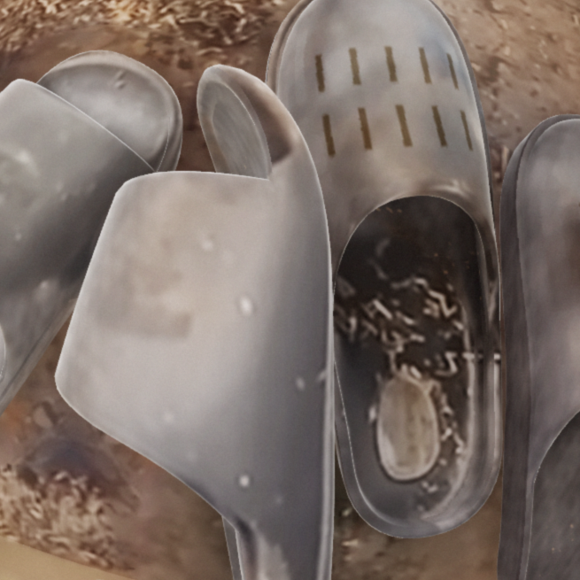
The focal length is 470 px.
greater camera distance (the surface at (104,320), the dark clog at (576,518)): the dark clog at (576,518)
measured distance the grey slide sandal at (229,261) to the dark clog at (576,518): 24 cm
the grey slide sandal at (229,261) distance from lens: 13 cm
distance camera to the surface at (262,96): 14 cm
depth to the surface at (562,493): 21 cm
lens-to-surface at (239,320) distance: 13 cm
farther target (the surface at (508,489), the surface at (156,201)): the surface at (508,489)
